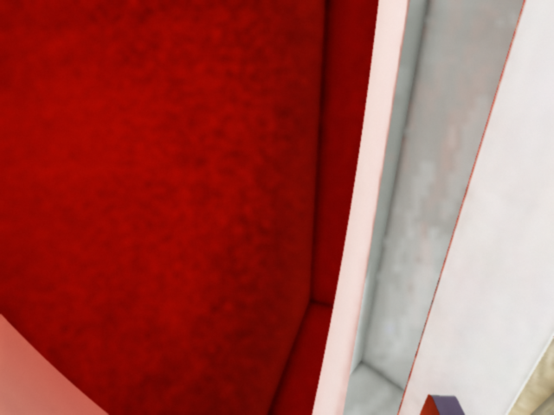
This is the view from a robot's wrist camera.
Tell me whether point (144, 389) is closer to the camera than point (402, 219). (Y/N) Y
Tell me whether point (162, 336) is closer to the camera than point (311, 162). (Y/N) Y
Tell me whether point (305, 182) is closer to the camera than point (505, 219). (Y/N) N
